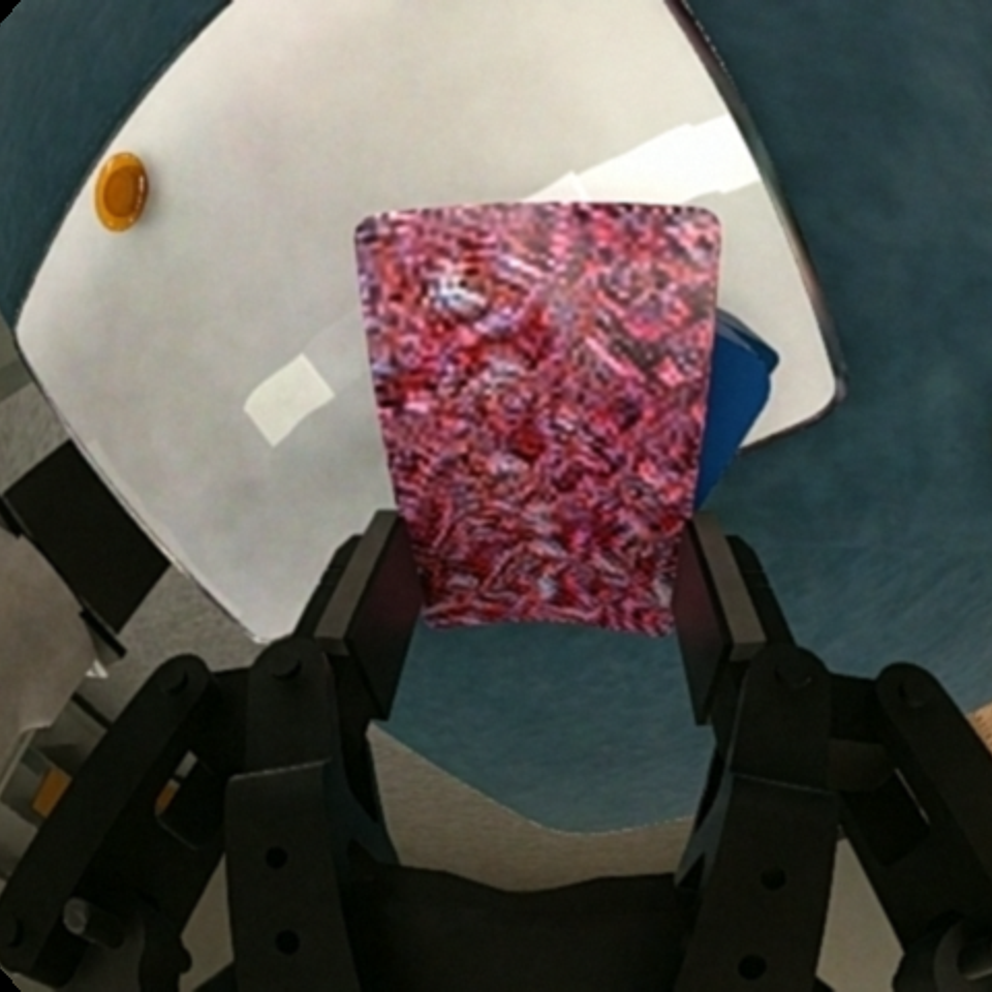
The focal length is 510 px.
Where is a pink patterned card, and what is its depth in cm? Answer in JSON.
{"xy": [596, 426], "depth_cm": 8.9}
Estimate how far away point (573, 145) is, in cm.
11.5
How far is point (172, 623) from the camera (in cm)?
138.1
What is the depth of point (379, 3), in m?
0.088
